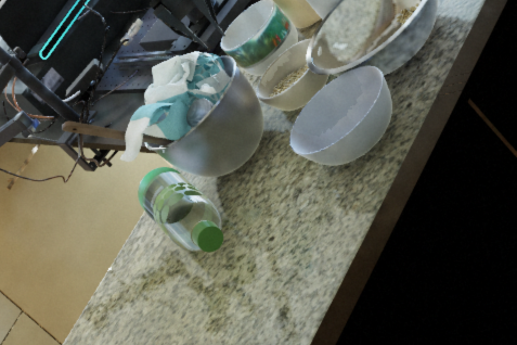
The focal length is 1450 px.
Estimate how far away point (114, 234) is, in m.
3.95
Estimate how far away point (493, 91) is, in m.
2.13
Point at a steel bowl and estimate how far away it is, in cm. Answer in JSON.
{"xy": [373, 8], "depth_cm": 229.5}
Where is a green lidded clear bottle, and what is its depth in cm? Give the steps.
Location: (172, 208)
Endpoints: (159, 226), (197, 188)
Span in the image = √((197 − 159)² + (226 − 188)²) = 54 px
Actual span ≈ 8.2 cm
Distance from the camera = focal length × actual span ÷ span in the image = 1450 × 8.2 ÷ 54 = 220.2 cm
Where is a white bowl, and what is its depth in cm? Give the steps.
Location: (339, 113)
Endpoints: (307, 158), (385, 80)
Span in the image = √((385 − 307)² + (158 − 80)²) = 110 px
Actual span ≈ 15.4 cm
Distance from the camera = focal length × actual span ÷ span in the image = 1450 × 15.4 ÷ 110 = 203.0 cm
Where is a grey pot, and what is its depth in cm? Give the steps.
Location: (212, 138)
Endpoints: (180, 169), (252, 87)
Span in the image = √((252 − 180)² + (169 − 87)²) = 109 px
Actual span ≈ 17.1 cm
Distance from the camera = focal length × actual span ÷ span in the image = 1450 × 17.1 ÷ 109 = 227.5 cm
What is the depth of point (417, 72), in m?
2.13
